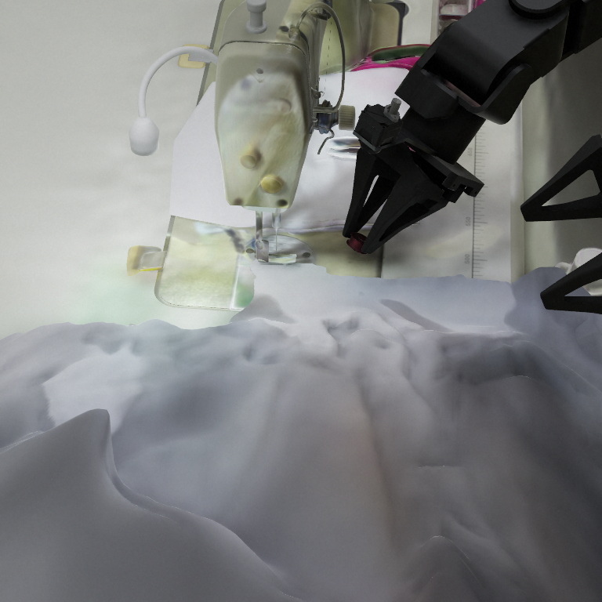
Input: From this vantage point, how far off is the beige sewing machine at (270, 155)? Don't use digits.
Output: One hundred thirty-six centimetres.
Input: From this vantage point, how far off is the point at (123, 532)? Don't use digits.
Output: One hundred fifteen centimetres.
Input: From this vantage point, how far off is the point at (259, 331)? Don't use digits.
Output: One hundred thirty-six centimetres.
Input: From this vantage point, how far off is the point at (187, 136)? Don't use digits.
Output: One hundred fifty-nine centimetres.
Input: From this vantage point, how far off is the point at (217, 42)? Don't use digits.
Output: One hundred seventy-one centimetres.
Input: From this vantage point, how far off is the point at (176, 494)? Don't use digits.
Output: One hundred twenty-three centimetres.
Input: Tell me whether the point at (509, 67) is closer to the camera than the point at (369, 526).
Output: Nope.
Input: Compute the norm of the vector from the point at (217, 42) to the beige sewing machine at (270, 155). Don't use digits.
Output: Thirty-eight centimetres.
